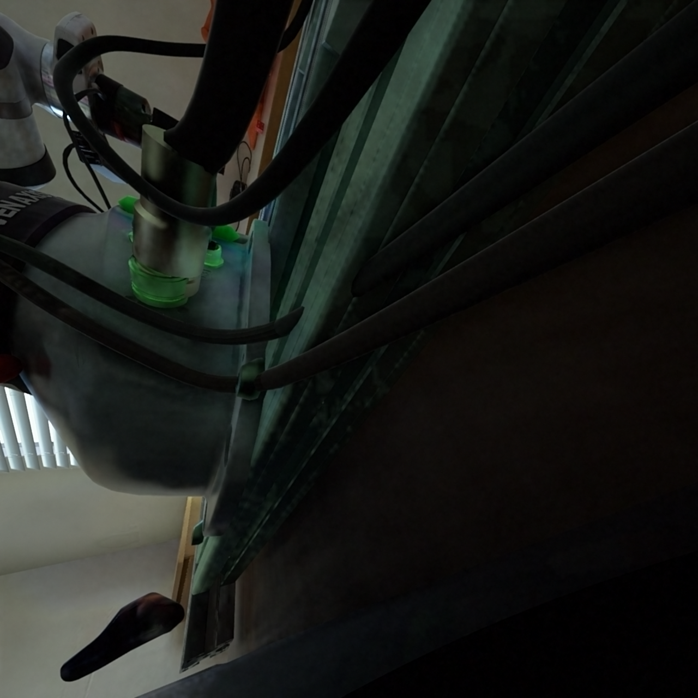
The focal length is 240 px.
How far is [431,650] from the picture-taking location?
0.037ft

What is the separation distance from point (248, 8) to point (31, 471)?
195.4cm

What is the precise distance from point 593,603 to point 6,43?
66.1 cm

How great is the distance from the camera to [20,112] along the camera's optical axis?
0.314 meters

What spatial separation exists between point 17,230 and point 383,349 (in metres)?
0.186

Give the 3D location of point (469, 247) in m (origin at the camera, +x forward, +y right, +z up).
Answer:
(0.056, 0.028, 0.023)

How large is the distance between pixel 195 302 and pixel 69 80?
0.093 m

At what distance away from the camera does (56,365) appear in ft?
0.324

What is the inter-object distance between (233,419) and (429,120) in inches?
4.24

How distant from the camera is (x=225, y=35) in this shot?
0.066 m

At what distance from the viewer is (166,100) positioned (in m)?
0.700

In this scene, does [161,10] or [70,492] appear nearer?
[161,10]

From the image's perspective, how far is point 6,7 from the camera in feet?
1.797

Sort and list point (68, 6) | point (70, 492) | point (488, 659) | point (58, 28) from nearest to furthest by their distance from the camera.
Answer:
point (488, 659) < point (58, 28) < point (68, 6) < point (70, 492)

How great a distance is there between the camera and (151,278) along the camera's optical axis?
107 mm

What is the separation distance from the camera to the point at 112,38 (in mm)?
119

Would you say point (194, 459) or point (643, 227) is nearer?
point (643, 227)

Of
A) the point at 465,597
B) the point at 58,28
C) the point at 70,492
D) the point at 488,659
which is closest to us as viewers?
the point at 465,597

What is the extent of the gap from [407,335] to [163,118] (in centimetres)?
56.7

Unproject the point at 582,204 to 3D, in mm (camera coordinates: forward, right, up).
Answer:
(23, 22, 13)

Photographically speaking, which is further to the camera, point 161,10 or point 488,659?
point 161,10

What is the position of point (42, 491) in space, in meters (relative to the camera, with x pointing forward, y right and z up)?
(1.227, -1.551, -0.723)

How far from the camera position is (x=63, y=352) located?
98mm
